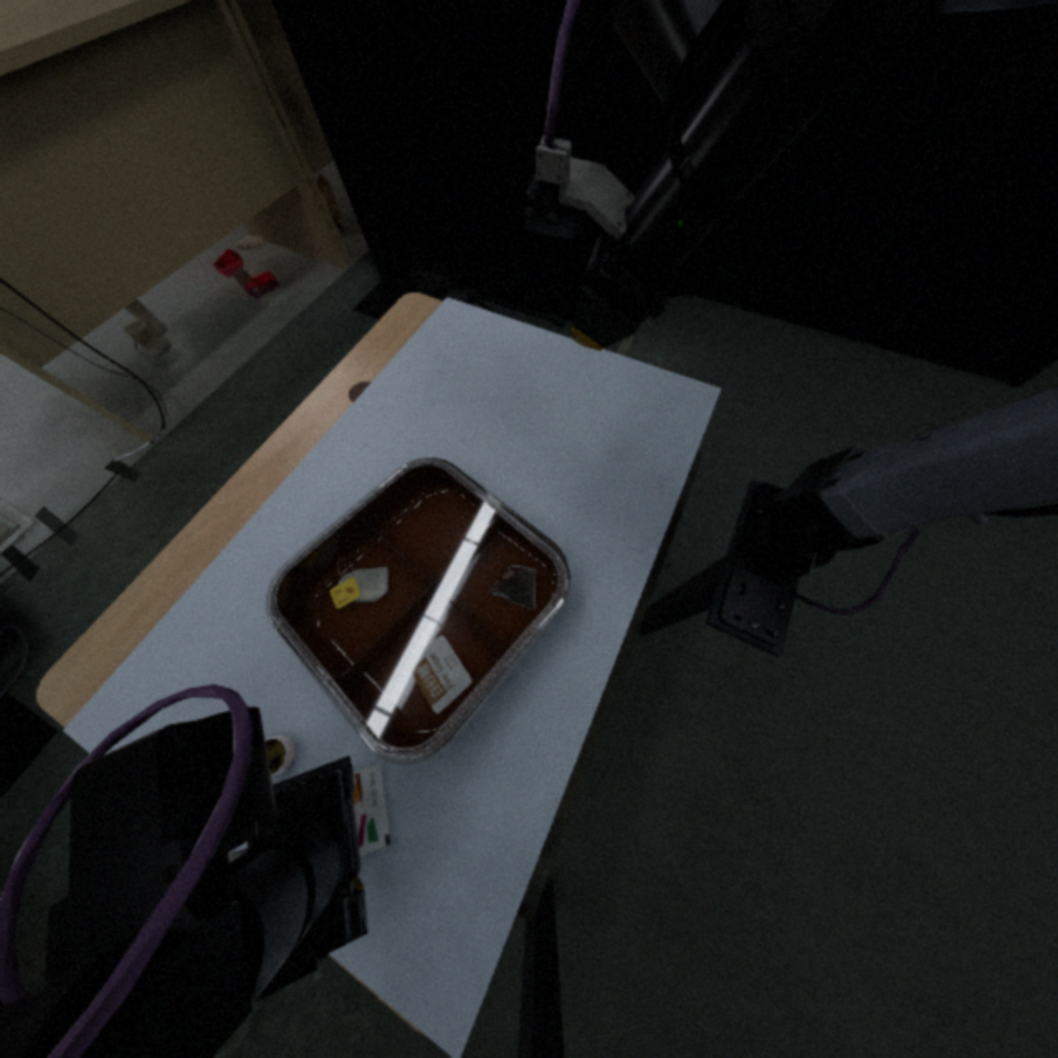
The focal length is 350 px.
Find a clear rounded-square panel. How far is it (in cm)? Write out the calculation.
Location: (424, 617)
Opposite edges: (328, 697), (497, 499)
Span in the image = √((497 − 328)² + (697 − 499)²) = 260 px
True span ≈ 25.3 cm
Depth = focal length × true span / span in the image = 350 × 25.3 / 260 = 34.1 cm
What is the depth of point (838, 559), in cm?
104.0
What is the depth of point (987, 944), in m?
0.716
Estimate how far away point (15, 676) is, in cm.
94.9
